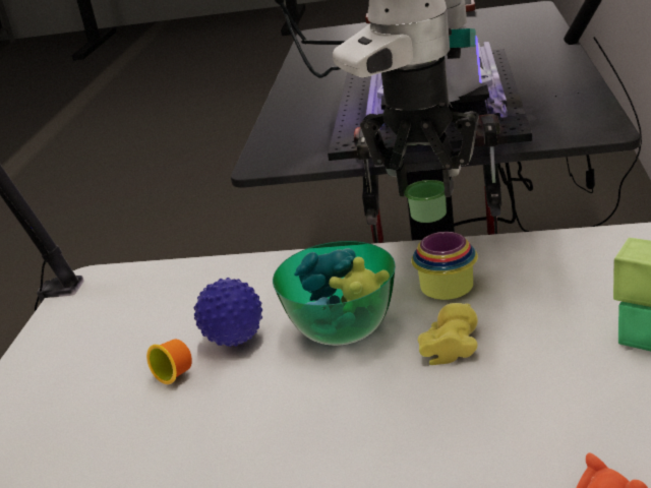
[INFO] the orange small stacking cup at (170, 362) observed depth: 41.3in
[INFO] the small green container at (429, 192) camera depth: 42.3in
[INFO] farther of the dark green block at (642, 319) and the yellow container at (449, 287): the yellow container
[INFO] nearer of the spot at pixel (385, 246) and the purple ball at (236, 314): the purple ball at (236, 314)
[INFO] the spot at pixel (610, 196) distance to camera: 102.7in
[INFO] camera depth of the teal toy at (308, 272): 41.5in
